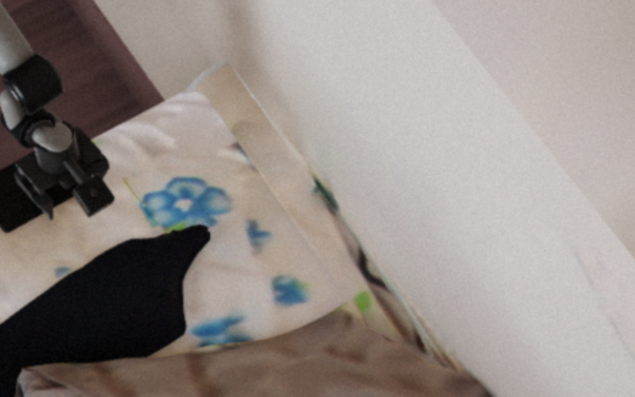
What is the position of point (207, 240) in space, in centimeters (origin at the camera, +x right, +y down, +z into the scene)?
(-15.4, 5.9, 275.8)

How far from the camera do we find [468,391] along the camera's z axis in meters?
2.64

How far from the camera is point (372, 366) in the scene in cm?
264.8

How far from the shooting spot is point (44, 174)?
2.67 m

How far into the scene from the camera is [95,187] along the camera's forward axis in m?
2.63

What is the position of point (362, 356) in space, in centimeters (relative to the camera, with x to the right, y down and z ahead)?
(6.0, 21.1, 266.0)

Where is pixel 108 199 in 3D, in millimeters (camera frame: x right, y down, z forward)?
(-277, 2, 2630)

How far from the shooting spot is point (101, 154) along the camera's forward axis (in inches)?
105.83

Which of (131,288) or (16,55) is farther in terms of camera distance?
(131,288)

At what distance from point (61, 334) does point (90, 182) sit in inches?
8.35

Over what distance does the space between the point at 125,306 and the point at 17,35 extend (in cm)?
40.4

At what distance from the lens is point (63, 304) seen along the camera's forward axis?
105.89 inches

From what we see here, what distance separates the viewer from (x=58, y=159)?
2.65 metres

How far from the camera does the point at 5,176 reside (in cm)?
277.1

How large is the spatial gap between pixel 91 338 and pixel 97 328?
1.6 centimetres

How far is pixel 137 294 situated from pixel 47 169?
21.1 cm

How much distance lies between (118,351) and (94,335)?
0.131 ft

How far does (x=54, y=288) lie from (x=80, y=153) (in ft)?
0.62

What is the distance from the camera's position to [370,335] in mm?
2684
